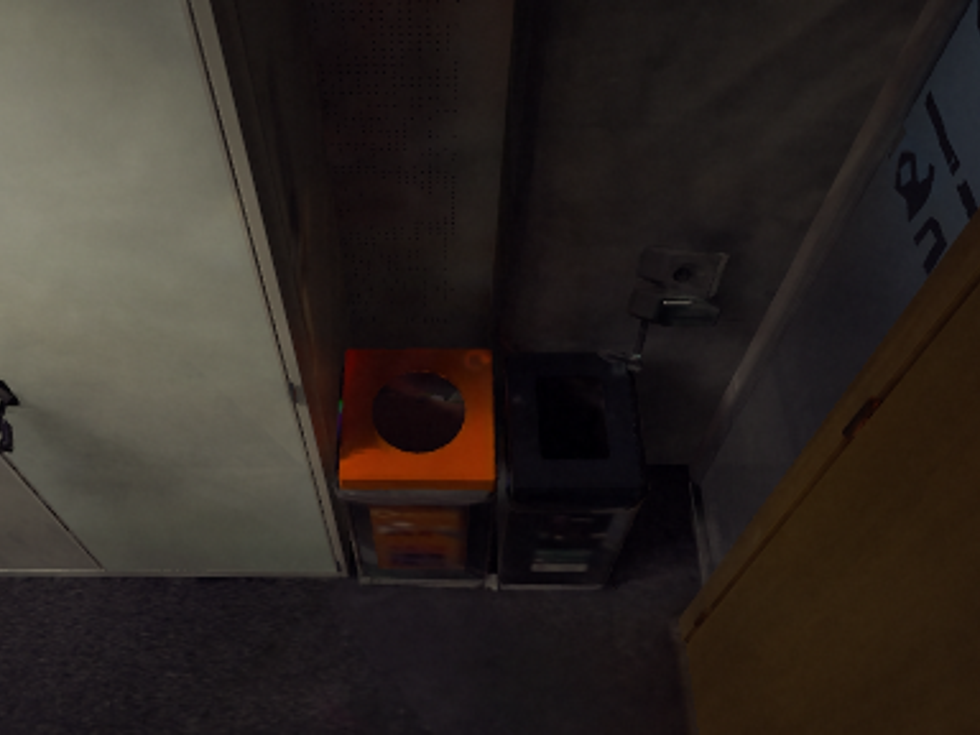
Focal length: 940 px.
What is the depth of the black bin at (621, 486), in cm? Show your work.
True size ≈ 26.6 cm
Opposite edges: (507, 426), (634, 426)
Size in the image = 634 - 507 = 127 px
Depth = focal length · true size / size in the image = 940 · 26.6 / 127 = 196.9 cm
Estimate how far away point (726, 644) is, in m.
2.07
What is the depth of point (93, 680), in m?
2.43
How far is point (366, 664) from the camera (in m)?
2.42
